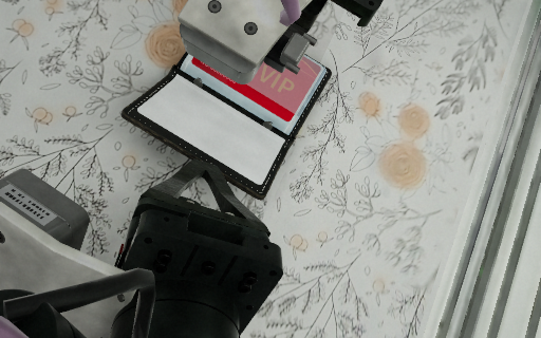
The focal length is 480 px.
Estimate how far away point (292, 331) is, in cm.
33.8
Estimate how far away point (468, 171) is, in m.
0.40
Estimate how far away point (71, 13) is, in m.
0.36
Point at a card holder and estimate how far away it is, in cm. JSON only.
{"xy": [228, 142], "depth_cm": 33.1}
